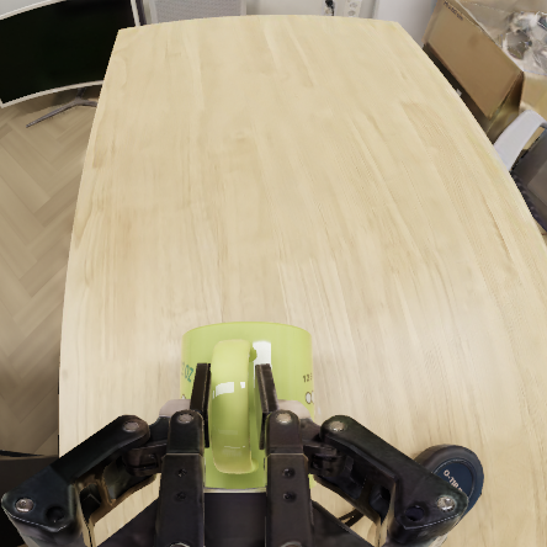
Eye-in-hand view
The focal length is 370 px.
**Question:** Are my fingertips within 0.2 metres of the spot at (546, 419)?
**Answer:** no

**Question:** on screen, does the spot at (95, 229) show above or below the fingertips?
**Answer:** above

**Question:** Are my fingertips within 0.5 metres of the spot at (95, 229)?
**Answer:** yes

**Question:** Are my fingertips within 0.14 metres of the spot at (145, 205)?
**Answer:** no

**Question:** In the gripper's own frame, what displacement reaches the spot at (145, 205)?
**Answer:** left by 0.084 metres; up by 0.059 metres; forward by 0.199 metres

